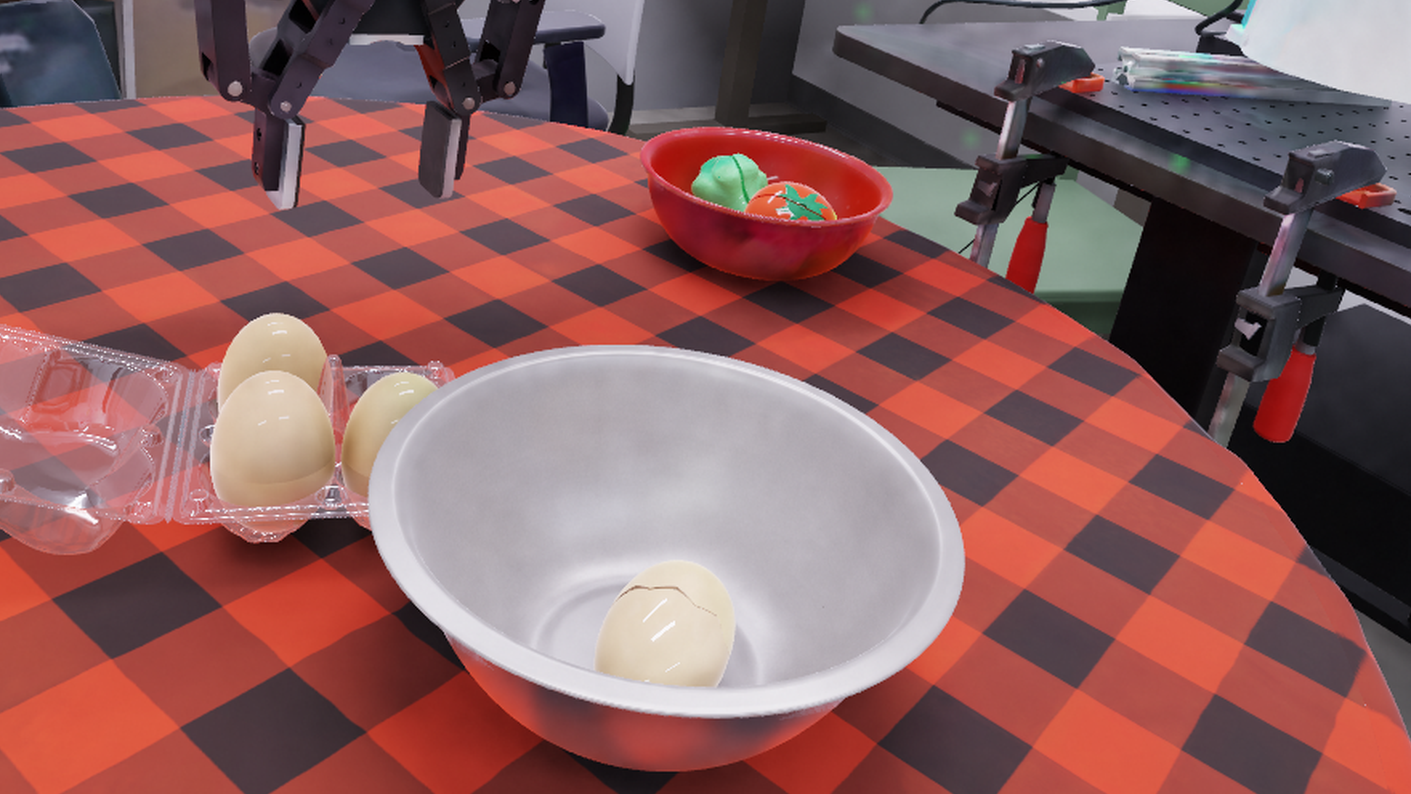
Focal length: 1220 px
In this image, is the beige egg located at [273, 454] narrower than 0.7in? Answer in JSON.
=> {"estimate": false}
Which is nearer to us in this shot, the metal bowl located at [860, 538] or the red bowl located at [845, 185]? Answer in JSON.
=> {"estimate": "metal bowl"}
